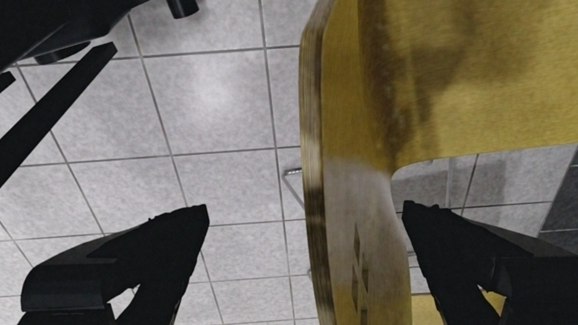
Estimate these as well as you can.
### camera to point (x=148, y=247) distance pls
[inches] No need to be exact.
4 inches

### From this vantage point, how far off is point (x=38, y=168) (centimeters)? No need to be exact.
120 centimeters

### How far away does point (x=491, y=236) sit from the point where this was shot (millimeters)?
105 millimeters

